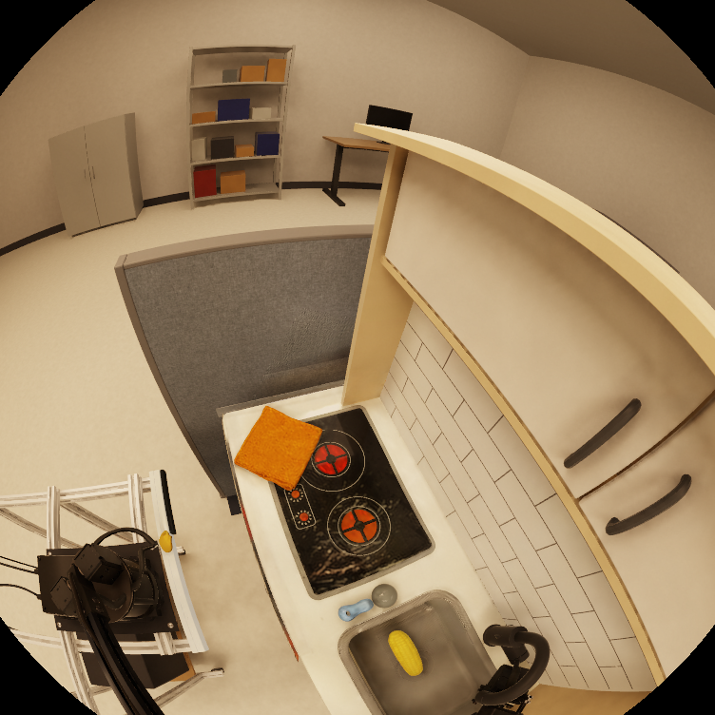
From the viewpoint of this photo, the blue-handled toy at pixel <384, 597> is 30.5 centimeters away.
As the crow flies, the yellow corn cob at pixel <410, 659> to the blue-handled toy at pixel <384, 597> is 12.2 centimeters.
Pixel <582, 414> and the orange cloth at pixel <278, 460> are 39.3 centimeters apart.
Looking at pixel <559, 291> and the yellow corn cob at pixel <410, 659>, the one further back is the yellow corn cob at pixel <410, 659>.
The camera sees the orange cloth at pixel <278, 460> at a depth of 42.4 centimeters.
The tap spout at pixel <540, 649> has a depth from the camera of 17.3 centimeters.
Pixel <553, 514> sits 22.7 centimeters from the camera.
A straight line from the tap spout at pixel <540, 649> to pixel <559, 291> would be 35.5 centimeters long.
